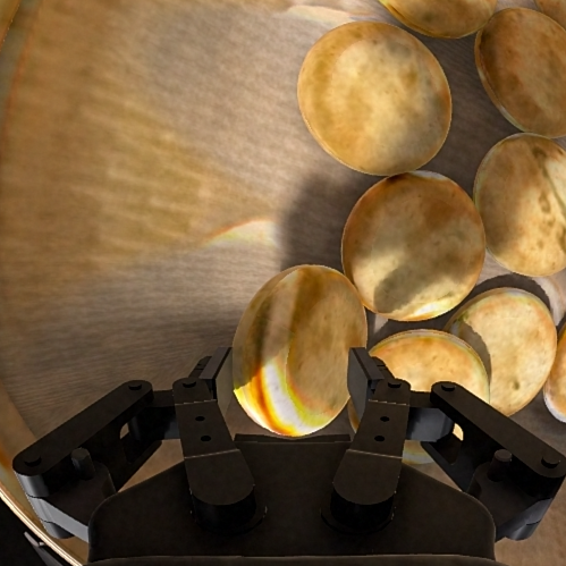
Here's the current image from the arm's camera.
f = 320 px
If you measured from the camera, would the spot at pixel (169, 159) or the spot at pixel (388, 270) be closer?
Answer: The spot at pixel (169, 159)
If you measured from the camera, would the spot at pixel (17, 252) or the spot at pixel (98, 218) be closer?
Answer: The spot at pixel (17, 252)
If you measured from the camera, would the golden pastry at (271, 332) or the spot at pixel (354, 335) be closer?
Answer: The golden pastry at (271, 332)
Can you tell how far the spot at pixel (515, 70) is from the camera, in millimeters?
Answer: 134 mm
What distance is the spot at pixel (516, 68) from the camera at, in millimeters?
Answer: 134 mm
